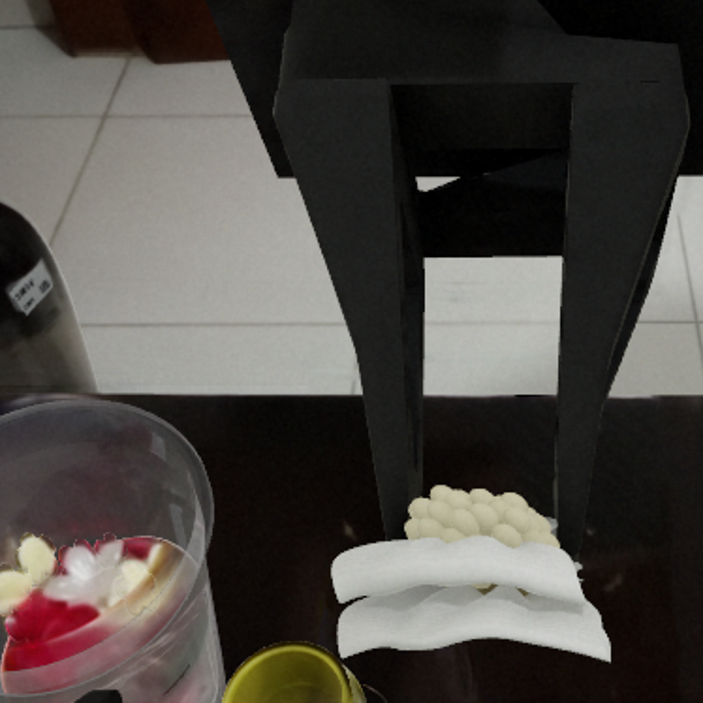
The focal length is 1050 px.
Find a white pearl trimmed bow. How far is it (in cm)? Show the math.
Position in the image: (461, 570)
Edge pixels: (331, 570), (577, 574)
Span in the image = sqrt((577 - 331)**2 + (574 - 570)**2) = 246 px
True span ~ 3.4 cm
Distance from the camera = focal length * true span / span in the image = 1050 * 3.4 / 246 = 14.5 cm
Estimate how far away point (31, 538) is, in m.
0.277
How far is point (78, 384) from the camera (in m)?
1.150
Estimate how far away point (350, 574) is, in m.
0.145
